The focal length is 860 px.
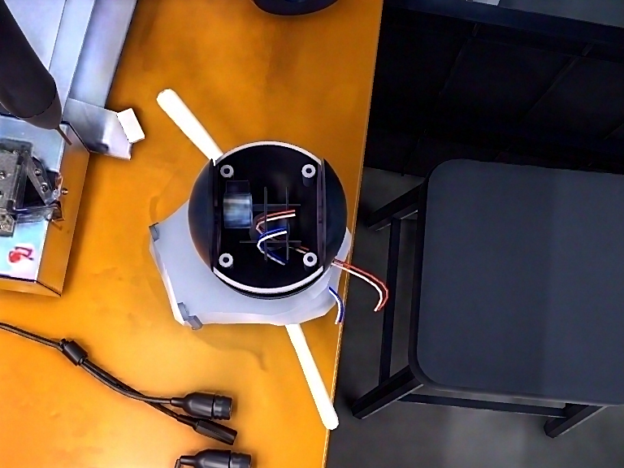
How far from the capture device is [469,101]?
3.754 feet

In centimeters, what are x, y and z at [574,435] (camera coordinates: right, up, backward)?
(43.3, -33.3, -141.7)

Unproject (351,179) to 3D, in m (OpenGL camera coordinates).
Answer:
(0.033, 0.046, -0.723)

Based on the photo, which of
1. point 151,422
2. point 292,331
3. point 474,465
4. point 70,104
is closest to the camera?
point 292,331

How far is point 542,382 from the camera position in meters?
0.985

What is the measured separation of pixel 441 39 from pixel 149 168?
1.334 feet

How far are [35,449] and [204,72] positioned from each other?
33.8 centimetres

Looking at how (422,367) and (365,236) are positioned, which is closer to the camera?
(422,367)

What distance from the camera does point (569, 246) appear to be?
1.021 m

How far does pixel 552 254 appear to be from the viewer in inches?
40.09

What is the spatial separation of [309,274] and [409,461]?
907mm

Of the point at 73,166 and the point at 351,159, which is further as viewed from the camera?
the point at 351,159

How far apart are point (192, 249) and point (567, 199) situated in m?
0.581

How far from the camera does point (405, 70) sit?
1.074 m

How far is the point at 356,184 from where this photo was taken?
28.42 inches

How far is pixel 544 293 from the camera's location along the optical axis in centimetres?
100.8

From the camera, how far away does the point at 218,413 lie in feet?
2.164

